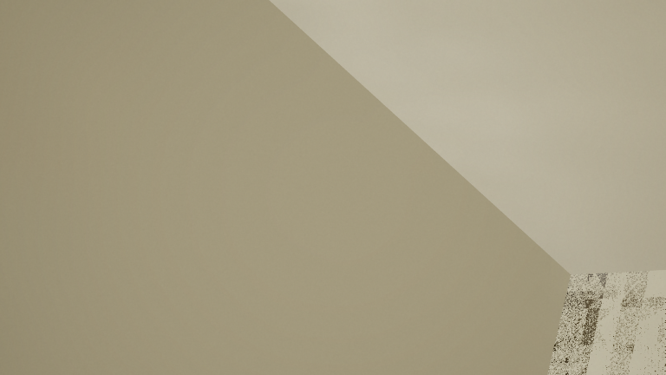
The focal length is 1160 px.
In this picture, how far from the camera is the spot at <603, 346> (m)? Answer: 2.23
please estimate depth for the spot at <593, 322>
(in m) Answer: 2.28
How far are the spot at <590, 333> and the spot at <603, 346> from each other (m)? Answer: 0.04
